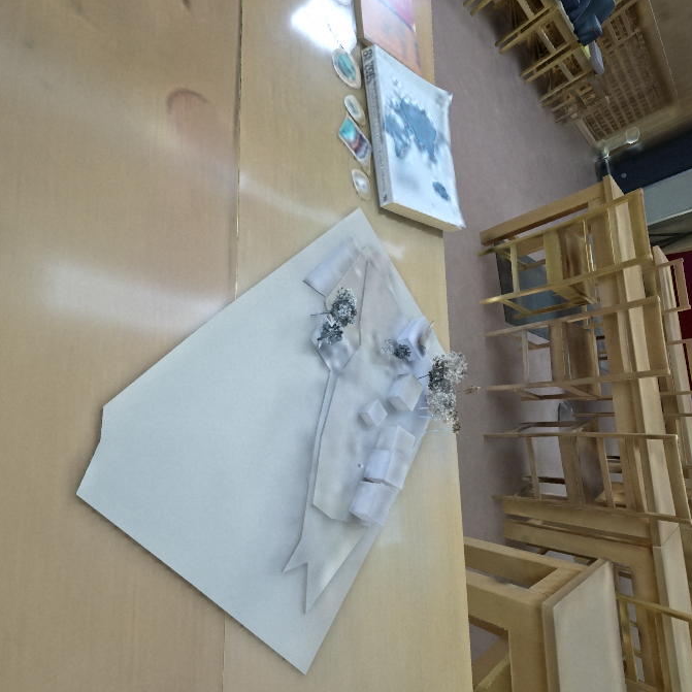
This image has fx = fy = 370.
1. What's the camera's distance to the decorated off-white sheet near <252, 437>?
41.5 cm
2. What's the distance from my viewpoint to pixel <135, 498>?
33.4 cm
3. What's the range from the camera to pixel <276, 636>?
39.4 cm
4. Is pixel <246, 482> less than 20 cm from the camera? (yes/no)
no
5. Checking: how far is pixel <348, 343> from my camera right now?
52.8 cm
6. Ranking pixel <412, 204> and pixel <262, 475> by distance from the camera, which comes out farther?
pixel <412, 204>
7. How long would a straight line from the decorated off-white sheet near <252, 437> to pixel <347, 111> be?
52.9 cm
